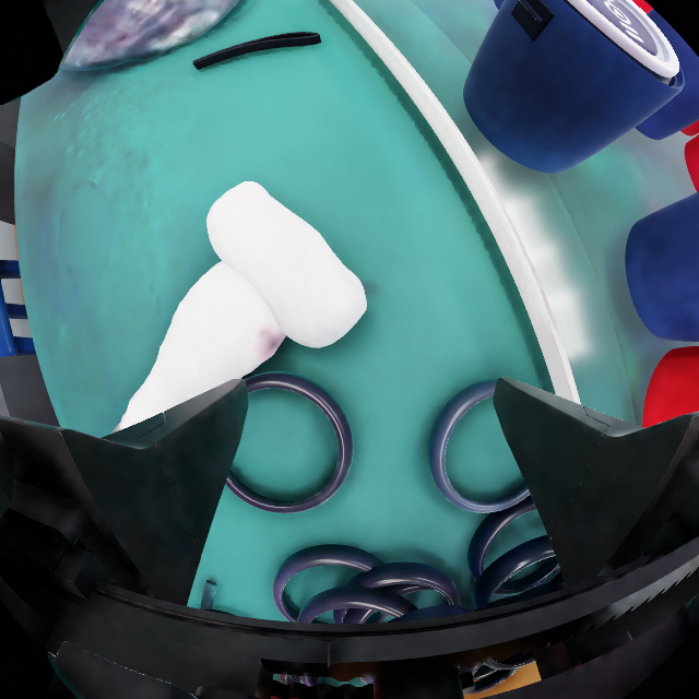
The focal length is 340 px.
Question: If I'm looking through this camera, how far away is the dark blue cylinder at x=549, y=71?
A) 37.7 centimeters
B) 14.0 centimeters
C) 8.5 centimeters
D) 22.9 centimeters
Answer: C

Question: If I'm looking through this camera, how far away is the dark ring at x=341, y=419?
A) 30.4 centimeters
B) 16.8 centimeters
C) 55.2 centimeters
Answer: B

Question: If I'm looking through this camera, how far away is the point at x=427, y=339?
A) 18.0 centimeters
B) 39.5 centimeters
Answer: A

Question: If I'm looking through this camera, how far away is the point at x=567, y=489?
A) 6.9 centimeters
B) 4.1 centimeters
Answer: A

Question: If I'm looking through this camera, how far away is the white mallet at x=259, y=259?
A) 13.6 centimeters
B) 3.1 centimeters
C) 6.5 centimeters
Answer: A

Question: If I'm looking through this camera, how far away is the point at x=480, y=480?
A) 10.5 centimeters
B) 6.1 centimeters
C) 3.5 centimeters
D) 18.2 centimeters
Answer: D

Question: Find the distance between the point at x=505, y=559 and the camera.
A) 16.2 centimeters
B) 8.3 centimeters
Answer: A

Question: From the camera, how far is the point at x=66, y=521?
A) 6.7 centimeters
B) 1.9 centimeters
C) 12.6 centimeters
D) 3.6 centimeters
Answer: D

